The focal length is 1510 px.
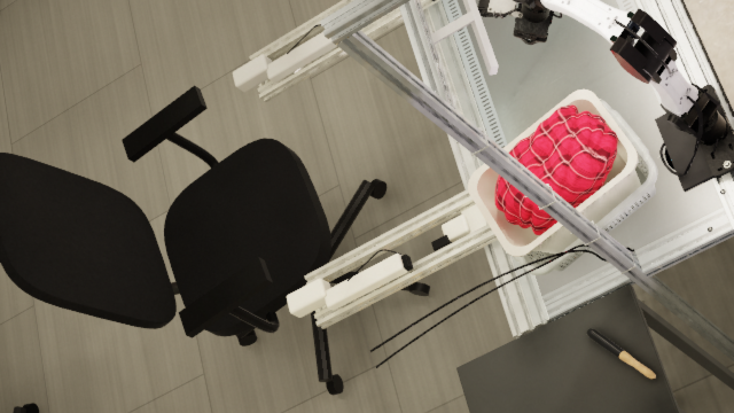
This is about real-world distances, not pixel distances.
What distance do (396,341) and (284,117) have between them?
0.90m

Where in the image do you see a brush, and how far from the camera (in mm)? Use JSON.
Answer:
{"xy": [618, 350], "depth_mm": 3023}

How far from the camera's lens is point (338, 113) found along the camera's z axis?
182.66 inches

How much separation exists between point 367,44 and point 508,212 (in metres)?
0.90

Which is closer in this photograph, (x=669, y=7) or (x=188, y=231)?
(x=669, y=7)

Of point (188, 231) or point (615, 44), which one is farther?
point (188, 231)

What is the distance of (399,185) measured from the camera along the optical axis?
442.4cm

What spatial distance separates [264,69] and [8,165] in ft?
2.26

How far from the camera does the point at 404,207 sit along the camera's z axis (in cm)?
438.8

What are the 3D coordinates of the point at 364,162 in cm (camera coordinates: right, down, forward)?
(-0.9, -13.2, 452.2)

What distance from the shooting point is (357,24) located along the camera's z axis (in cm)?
216.9

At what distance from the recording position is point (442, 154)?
438.3cm

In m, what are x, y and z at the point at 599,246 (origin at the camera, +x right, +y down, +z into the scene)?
(0.452, 0.077, 2.940)

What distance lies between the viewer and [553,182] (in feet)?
9.76

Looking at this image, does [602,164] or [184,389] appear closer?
[602,164]

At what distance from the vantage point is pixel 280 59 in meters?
3.71

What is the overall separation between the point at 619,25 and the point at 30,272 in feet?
5.22

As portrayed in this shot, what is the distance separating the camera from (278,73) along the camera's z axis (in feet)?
12.13
